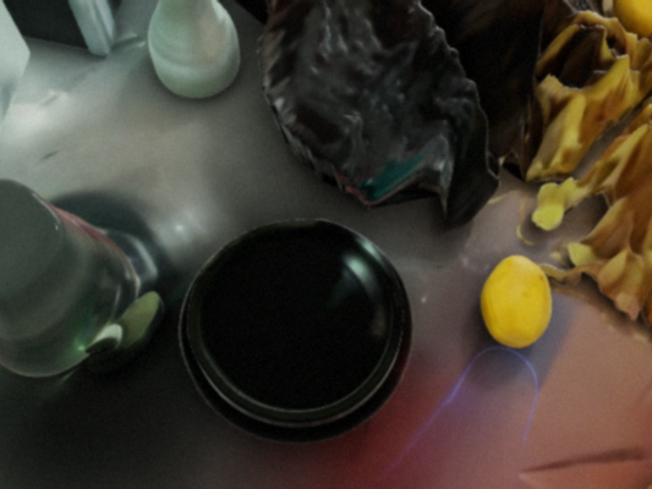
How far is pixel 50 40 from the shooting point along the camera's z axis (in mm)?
825

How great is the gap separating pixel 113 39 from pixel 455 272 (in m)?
0.384

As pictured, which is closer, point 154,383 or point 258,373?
point 258,373

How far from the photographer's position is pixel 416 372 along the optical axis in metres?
0.725

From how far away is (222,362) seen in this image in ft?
2.115

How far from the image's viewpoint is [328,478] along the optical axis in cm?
69.5

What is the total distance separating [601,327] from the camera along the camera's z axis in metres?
0.739

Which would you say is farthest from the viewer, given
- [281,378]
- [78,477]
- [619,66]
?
[619,66]

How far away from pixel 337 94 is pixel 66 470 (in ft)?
1.200

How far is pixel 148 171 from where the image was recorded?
787 mm

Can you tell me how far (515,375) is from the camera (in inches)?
28.52

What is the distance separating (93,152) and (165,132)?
0.066 m

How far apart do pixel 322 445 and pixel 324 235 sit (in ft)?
0.552

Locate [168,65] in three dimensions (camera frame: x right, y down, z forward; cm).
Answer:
(-13.6, -15.5, 77.0)

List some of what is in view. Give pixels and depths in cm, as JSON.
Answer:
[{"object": "pale green bottle", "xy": [204, 29], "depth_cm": 74.3}, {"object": "peeled yellow potato", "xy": [521, 324], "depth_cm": 69.3}, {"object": "black round container", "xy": [291, 289], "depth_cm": 66.3}]

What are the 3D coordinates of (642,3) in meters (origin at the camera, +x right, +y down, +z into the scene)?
(0.289, -0.220, 0.805)

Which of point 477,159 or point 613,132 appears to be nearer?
point 477,159

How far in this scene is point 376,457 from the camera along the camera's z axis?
2.298ft
